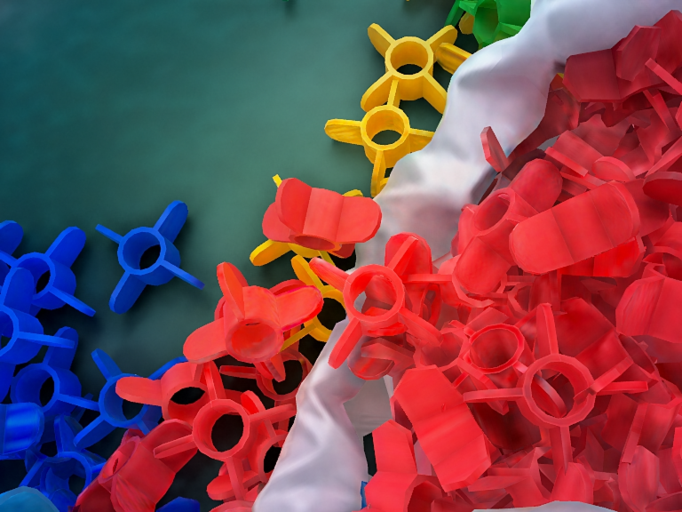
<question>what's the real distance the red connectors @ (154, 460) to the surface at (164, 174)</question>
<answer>13.4 cm</answer>
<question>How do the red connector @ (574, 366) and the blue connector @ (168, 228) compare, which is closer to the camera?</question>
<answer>the red connector</answer>
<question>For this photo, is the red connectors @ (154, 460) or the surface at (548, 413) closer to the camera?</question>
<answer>the surface at (548, 413)</answer>
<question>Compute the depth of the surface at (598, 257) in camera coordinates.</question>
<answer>24.3 cm</answer>
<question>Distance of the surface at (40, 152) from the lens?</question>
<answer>34.6 cm</answer>
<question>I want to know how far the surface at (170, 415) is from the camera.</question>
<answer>27.8 cm</answer>
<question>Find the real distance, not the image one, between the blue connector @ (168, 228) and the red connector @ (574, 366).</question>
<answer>18.4 cm</answer>
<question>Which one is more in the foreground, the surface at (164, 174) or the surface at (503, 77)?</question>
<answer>the surface at (503, 77)</answer>
